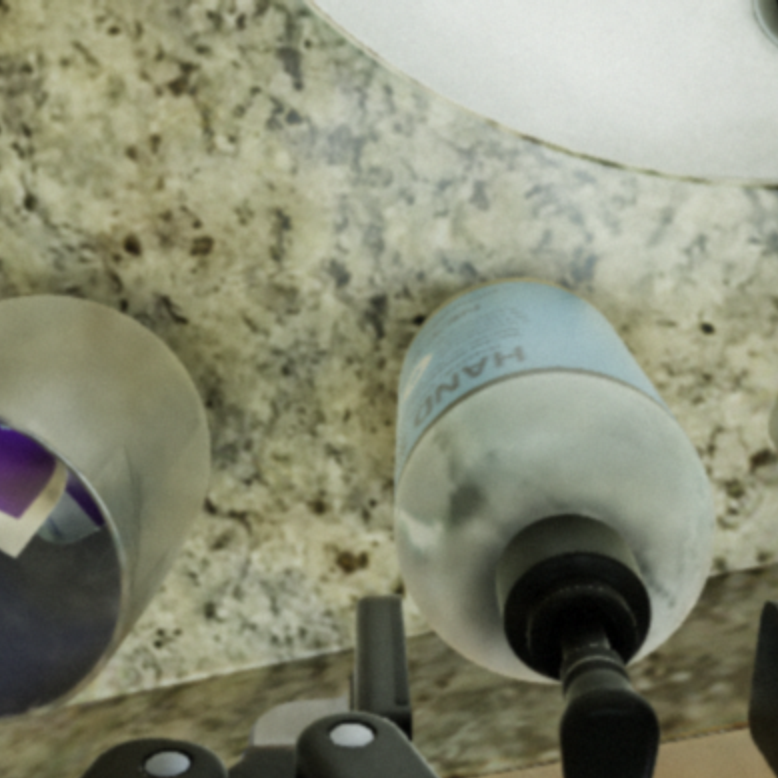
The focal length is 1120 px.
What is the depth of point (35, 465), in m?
0.230
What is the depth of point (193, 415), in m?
0.300
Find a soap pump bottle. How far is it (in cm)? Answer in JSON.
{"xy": [553, 441], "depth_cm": 21.2}
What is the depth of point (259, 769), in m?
0.123
